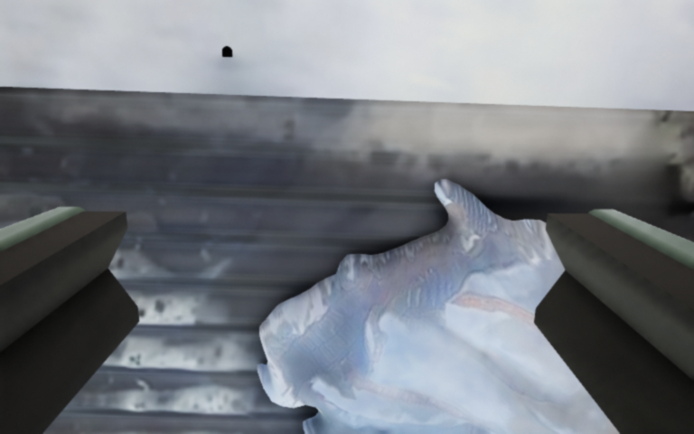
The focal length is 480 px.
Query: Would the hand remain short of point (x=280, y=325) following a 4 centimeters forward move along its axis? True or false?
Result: True.
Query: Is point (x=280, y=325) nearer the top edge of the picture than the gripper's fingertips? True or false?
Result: False.
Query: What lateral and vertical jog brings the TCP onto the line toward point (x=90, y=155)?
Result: 11 centimeters left and 0 centimeters up.
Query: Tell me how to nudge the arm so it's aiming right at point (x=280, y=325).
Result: 3 centimeters left and 7 centimeters down.
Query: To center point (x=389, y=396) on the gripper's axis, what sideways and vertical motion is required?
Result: 2 centimeters right and 9 centimeters down.
